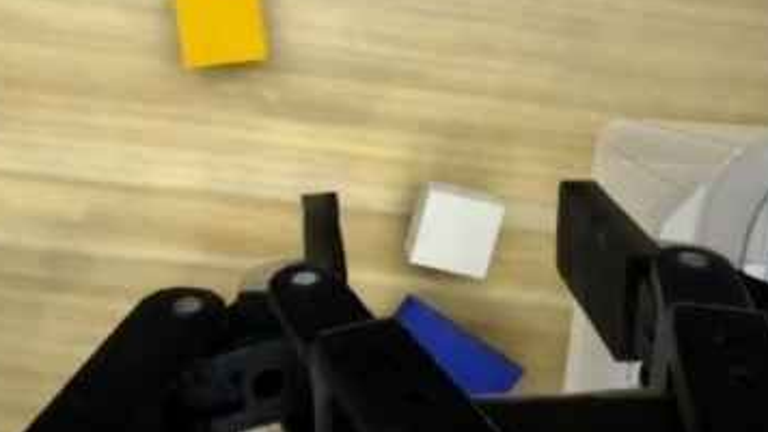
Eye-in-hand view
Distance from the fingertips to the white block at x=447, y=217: 0.15 m.
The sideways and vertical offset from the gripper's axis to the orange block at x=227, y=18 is 0.06 m to the left and 0.02 m up.
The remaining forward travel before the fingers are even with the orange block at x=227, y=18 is 0.14 m.
